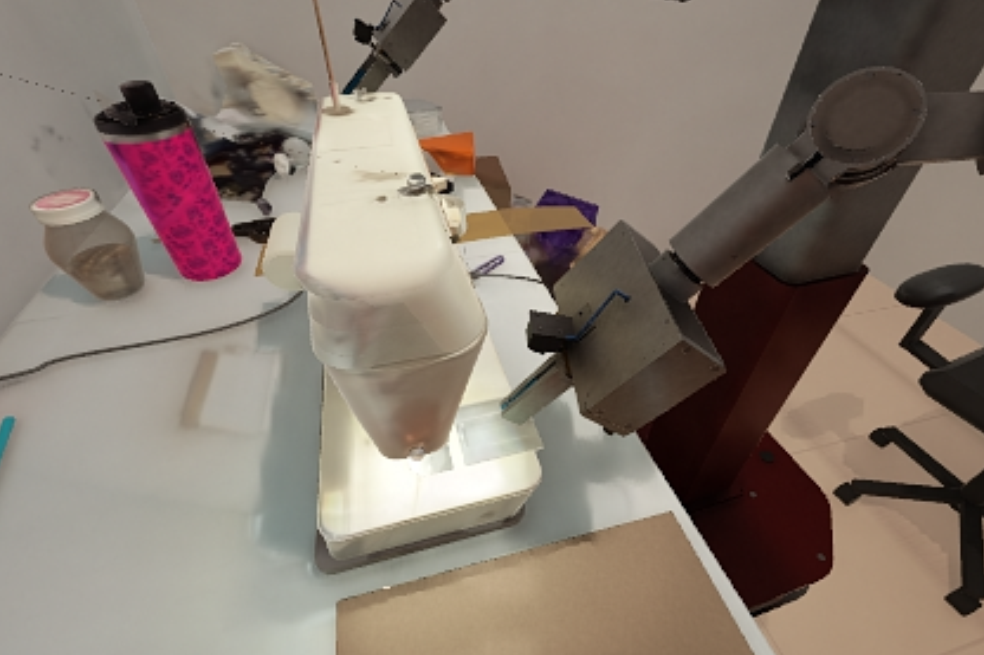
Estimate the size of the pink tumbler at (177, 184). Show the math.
True size ≈ 21.6 cm
Opposite edges: (147, 132), (228, 274)
Apparent size = √((228 − 147)² + (274 − 132)²) = 163 px
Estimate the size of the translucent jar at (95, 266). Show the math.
True size ≈ 11.9 cm
Opposite edges: (84, 219), (104, 300)
Apparent size = √((104 − 84)² + (300 − 219)²) = 83 px
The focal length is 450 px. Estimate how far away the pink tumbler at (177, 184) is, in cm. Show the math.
Depth = focal length × true size / apparent size = 450 × 21.6 / 163 = 59.6 cm
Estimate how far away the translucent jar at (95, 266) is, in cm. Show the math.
Depth = focal length × true size / apparent size = 450 × 11.9 / 83 = 64.5 cm
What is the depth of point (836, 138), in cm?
24.5
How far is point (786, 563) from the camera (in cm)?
80.8
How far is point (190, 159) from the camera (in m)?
0.602
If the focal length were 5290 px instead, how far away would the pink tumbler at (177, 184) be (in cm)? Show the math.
Depth = focal length × true size / apparent size = 5290 × 21.6 / 163 = 701.0 cm
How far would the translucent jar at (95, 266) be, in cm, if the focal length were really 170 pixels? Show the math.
Depth = focal length × true size / apparent size = 170 × 11.9 / 83 = 24.4 cm
